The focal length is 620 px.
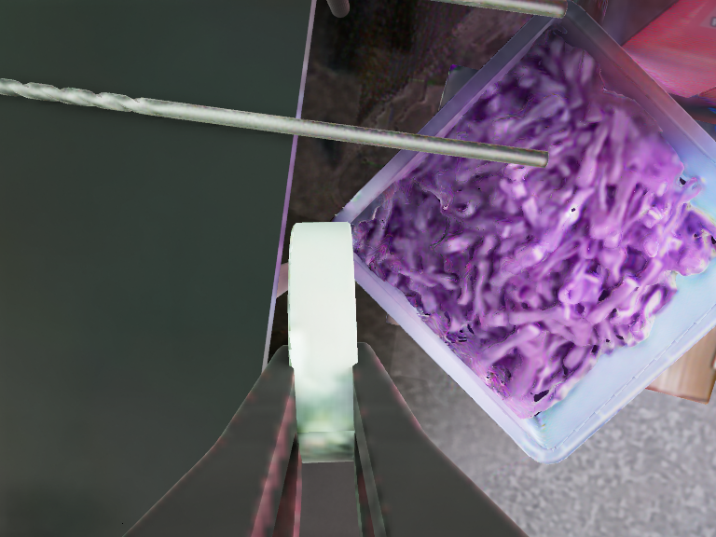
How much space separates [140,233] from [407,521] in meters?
0.171

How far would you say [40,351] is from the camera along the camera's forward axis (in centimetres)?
21.5

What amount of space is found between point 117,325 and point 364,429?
0.157 m

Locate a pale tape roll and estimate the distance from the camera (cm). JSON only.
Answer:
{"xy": [329, 354], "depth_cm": 9.8}

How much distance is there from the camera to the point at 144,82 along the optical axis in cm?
20.4

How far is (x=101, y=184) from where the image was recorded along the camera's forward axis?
0.208m

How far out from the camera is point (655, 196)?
558 mm

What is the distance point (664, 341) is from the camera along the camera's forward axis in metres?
0.543

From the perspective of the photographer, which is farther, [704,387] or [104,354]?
[704,387]

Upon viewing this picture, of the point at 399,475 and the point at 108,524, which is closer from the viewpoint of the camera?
the point at 399,475

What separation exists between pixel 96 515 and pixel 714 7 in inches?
17.80

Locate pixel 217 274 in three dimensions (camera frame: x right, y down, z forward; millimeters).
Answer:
(-47, 2, 207)

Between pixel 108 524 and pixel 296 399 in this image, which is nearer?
pixel 296 399

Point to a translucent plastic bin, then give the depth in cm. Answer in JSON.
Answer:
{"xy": [569, 433], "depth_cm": 54.9}

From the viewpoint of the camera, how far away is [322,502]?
2.434 ft

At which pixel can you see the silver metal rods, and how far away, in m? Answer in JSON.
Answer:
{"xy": [442, 146], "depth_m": 0.193}

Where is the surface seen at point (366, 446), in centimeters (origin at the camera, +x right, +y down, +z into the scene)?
(0.1, 2.2, 7.5)

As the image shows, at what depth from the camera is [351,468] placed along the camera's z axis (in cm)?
73.5

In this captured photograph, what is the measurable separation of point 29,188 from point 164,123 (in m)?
0.052

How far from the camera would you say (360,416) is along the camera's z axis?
0.272ft
